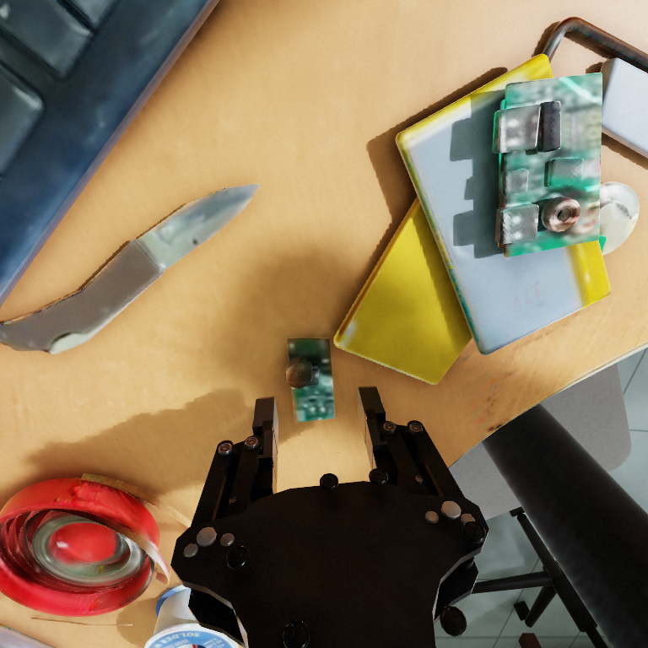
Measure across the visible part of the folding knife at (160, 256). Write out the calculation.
Physical size ≈ 12.2 cm
Opposite edges: (15, 350), (251, 198)
Apparent size = √((251 - 15)² + (350 - 198)²) = 281 px
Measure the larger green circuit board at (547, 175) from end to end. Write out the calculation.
Physical size ≈ 5.7 cm
Opposite edges: (547, 78), (547, 249)
Apparent size = 249 - 78 = 171 px
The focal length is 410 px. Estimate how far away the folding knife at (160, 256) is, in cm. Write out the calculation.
Depth = focal length · physical size / apparent size = 410 · 12.2 / 281 = 17.8 cm
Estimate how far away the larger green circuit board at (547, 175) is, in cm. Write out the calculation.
Depth = focal length · physical size / apparent size = 410 · 5.7 / 171 = 13.7 cm
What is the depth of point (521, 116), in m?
0.14
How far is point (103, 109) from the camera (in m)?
0.14
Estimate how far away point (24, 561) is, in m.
0.23
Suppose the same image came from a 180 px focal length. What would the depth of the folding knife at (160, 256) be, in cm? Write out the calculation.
Depth = focal length · physical size / apparent size = 180 · 12.2 / 281 = 7.8 cm
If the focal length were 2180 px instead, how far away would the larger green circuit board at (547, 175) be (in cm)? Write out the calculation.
Depth = focal length · physical size / apparent size = 2180 · 5.7 / 171 = 72.7 cm
